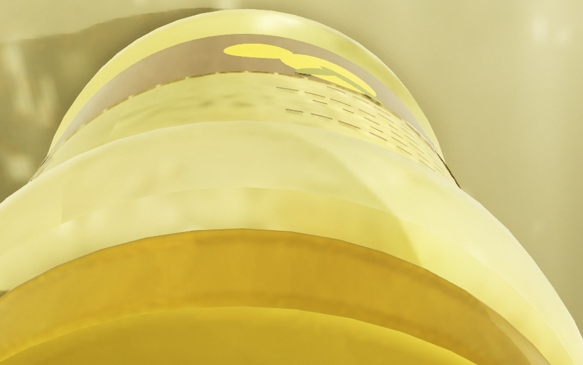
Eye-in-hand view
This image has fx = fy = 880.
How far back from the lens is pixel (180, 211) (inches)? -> 3.9 inches
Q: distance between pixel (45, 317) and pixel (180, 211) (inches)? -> 0.8 inches
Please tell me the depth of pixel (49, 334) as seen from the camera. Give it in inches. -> 3.1 inches
